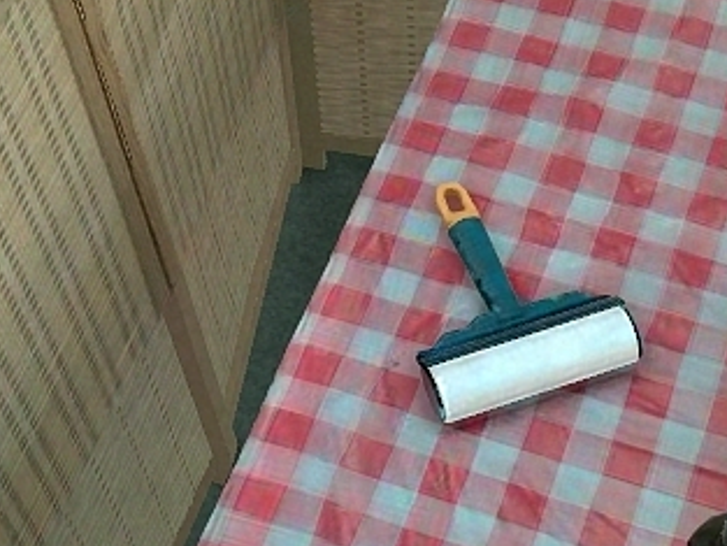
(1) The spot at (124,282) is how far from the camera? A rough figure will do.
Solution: The distance between the camera and the spot at (124,282) comes out to 5ft.
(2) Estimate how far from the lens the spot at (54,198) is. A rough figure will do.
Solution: The range from the camera to the spot at (54,198) is 5ft.
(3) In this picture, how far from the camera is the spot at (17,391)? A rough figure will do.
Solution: The camera sees the spot at (17,391) at a depth of 5ft.
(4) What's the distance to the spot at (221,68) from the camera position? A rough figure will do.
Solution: The depth of the spot at (221,68) is 6ft.
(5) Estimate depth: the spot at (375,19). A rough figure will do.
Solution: Looking through the camera, the spot at (375,19) is about 7ft away.
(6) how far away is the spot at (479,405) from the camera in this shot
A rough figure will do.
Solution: The depth of the spot at (479,405) is 4ft.
